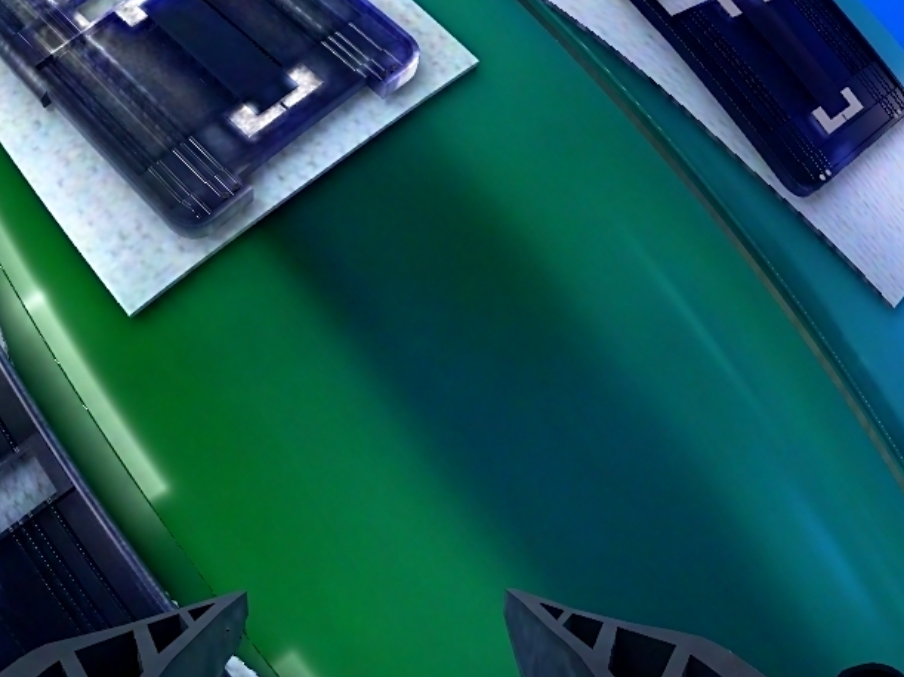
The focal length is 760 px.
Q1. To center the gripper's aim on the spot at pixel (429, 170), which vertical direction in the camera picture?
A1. Up.

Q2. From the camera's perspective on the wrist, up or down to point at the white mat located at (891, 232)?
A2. Up.

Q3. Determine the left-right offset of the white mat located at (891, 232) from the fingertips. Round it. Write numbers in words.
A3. Thirty-one centimetres to the right.

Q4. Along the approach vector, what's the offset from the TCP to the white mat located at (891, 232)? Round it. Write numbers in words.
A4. Twenty-eight centimetres.

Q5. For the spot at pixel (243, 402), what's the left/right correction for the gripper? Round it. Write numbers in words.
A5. Six centimetres to the left.

